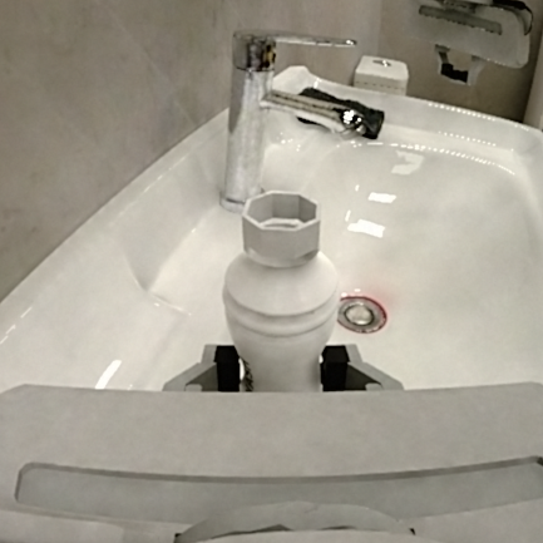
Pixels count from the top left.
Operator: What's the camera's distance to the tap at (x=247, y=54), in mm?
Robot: 386 mm
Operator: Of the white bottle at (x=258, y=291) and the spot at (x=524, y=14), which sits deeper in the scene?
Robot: The spot at (x=524, y=14)
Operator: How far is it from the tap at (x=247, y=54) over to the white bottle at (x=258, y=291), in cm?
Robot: 32.3 cm
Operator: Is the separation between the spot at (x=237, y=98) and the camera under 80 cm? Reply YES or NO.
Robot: YES
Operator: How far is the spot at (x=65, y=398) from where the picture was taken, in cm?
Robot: 12.8 cm
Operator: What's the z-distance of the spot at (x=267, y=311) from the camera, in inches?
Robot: 5.4 in
